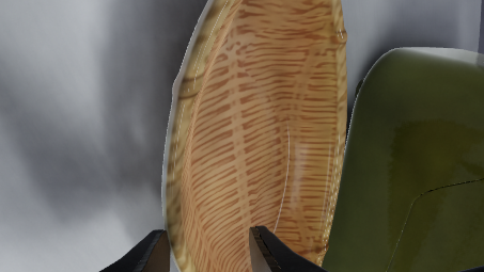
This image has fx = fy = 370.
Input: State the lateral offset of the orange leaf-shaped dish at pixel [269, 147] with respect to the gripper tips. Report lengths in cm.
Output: Right: 3.4 centimetres.
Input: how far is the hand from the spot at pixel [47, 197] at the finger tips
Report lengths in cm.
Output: ~6.5 centimetres.
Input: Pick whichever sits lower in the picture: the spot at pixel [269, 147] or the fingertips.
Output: The fingertips.
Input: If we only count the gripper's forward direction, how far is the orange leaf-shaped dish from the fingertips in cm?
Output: ~5.9 centimetres.
